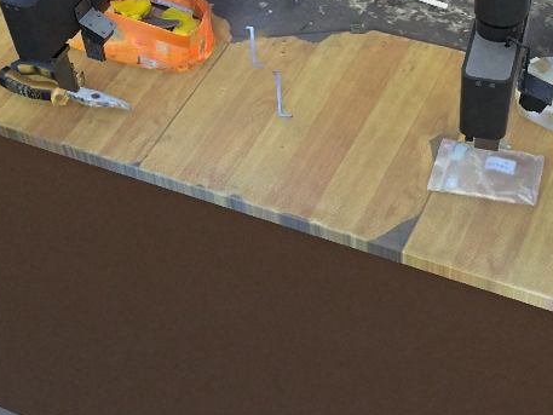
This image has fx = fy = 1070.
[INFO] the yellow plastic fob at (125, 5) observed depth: 131.0 cm
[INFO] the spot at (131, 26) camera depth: 124.1 cm
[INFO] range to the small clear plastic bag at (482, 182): 110.0 cm
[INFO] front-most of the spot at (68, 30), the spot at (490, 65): the spot at (490, 65)
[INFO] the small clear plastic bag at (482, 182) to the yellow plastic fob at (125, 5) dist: 50.3 cm
